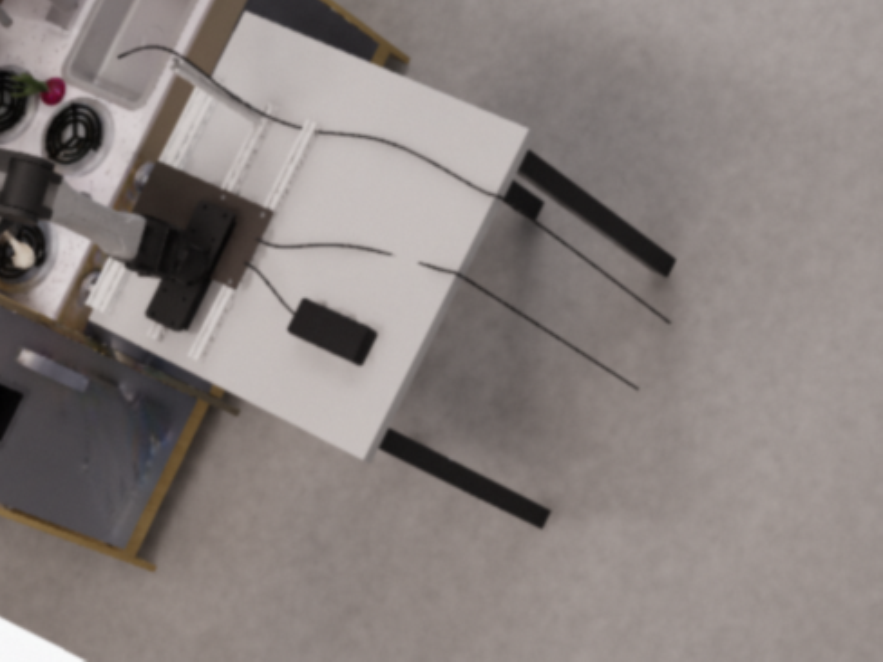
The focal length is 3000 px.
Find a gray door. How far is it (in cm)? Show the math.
Pixel: (94, 453)
Opposite edges: (13, 508), (89, 347)
Size in the image = √((89 − 13)² + (508 − 347)²) = 178 px
Real size ≈ 28.7 cm
Distance from the camera = focal length × real size ÷ size in the image = 3000 × 28.7 ÷ 178 = 483.7 cm
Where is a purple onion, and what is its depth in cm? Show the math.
Pixel: (49, 87)
Opposite edges: (12, 85), (65, 93)
Size in the image = √((65 − 12)² + (93 − 85)²) = 54 px
Real size ≈ 8.6 cm
Distance from the camera = focal length × real size ÷ size in the image = 3000 × 8.6 ÷ 54 = 477.8 cm
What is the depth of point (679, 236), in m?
4.93
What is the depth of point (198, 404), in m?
5.17
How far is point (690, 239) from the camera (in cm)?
492.1
